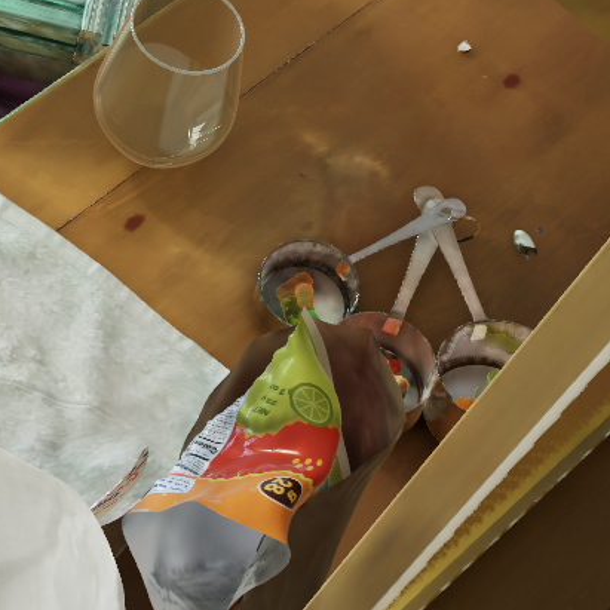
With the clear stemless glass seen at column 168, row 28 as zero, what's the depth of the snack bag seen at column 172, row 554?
around -40 centimeters
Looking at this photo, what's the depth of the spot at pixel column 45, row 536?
around 102 centimeters
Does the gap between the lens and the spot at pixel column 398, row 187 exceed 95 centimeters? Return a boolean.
true
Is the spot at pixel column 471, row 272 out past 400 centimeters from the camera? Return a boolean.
false
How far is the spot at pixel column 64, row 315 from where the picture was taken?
around 145 centimeters
